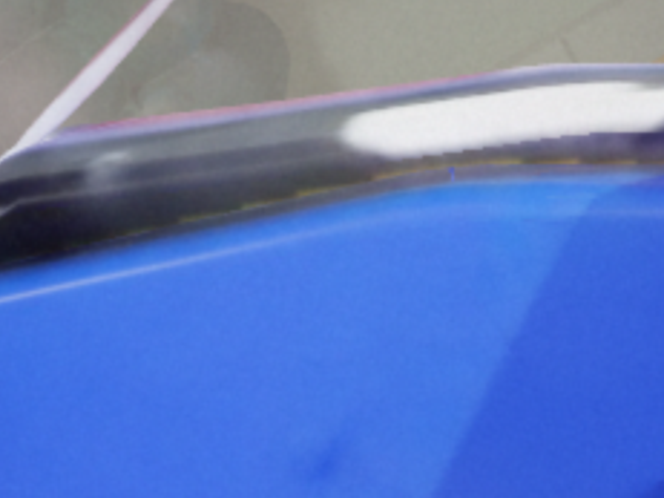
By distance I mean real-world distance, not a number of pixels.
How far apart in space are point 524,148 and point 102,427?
49 millimetres

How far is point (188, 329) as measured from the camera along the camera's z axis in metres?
0.136

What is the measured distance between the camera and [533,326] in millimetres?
136

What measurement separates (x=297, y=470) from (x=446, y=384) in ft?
0.055

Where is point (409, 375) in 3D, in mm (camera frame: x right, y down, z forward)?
(7, 12, 137)

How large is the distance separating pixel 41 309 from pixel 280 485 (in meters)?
0.028

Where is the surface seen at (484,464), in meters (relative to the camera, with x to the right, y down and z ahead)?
(0.015, 0.021, 0.140)

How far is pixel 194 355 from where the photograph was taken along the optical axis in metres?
0.137

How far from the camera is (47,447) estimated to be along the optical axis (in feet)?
0.460

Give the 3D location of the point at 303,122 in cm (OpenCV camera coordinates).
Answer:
(-0.3, -1.3, 15.3)

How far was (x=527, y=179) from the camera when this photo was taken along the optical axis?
136 millimetres

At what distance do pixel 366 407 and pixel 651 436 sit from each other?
2.7 cm

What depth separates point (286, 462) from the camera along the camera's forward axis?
14.0 centimetres

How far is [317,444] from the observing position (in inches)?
5.49

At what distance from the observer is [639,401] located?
13.8 cm

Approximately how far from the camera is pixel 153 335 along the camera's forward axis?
0.448 feet
